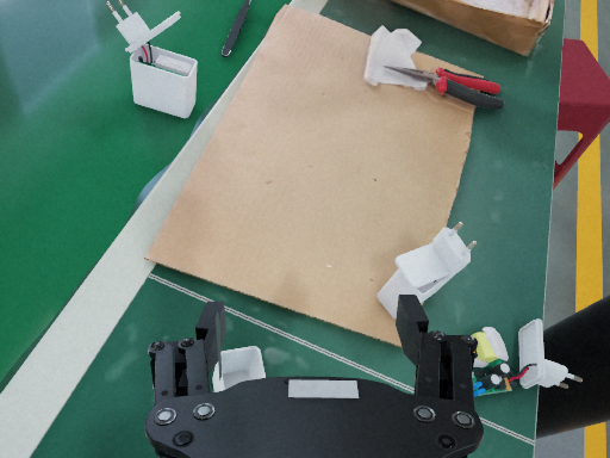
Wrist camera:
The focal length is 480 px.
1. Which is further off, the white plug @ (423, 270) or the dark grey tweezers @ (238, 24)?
dark grey tweezers
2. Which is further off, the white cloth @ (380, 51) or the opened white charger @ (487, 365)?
white cloth
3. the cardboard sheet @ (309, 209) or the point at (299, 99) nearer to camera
cardboard sheet @ (309, 209)
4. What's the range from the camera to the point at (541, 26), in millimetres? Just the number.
664
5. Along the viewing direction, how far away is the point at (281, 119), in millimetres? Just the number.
524
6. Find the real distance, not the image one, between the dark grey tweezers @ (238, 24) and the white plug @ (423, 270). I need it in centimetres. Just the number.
39.8
